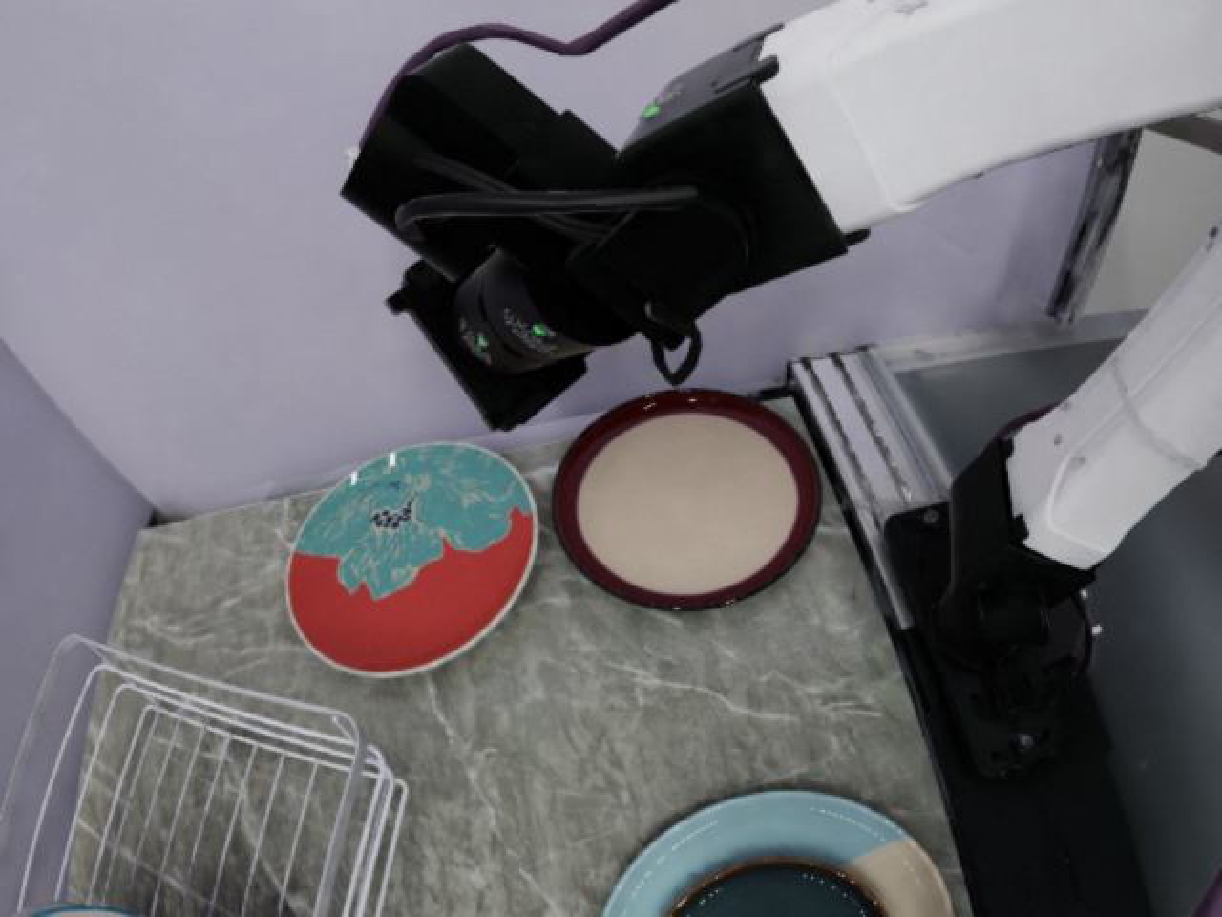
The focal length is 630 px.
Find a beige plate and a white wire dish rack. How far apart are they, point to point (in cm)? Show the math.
Beige plate: pixel (673, 493), depth ~ 48.3 cm
White wire dish rack: pixel (8, 803), depth ~ 25.3 cm
Difference across the image ~ 53.9 cm
Depth difference = 48.3 - 25.3 = 23.0 cm
Straight-line distance = sqrt(difference across the image**2 + depth difference**2) = sqrt(53.9**2 + 23.0**2) = 58.6 cm
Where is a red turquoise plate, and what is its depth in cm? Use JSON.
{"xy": [403, 589], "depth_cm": 45.9}
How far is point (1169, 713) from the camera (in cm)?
29.3
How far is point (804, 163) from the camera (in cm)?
14.4
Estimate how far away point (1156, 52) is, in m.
0.088
